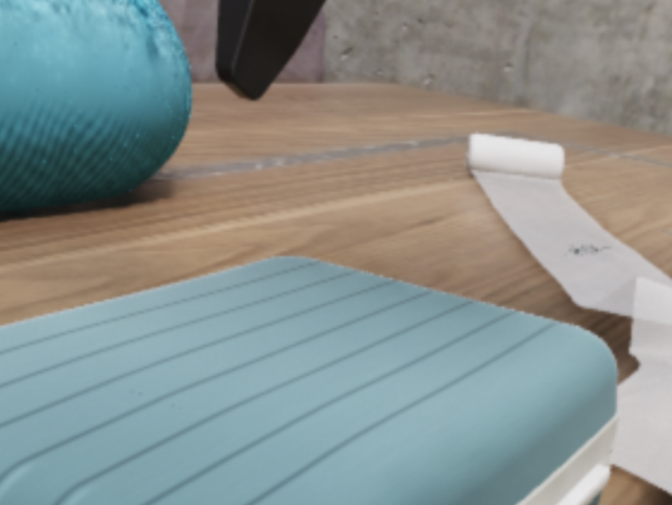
<question>Measure how far the spot at pixel (x=154, y=230) and the small teal case located at (x=46, y=472) are from each other.</question>
<answer>300 mm</answer>
<question>How much farther off is the spot at pixel (x=75, y=96) than the small teal case located at (x=46, y=472)?</question>
<answer>282 mm</answer>
<question>Judge whether the spot at pixel (x=460, y=3) lies more than 800 mm away from the camera. Reply YES or NO.</question>
<answer>YES</answer>
<question>Which of the spot at pixel (x=154, y=230) and the spot at pixel (x=668, y=137) is at the greater distance from the camera?</question>
<answer>the spot at pixel (x=668, y=137)</answer>
<question>Estimate how far from the lens the spot at pixel (x=515, y=32) is.</question>
<answer>1104 mm</answer>
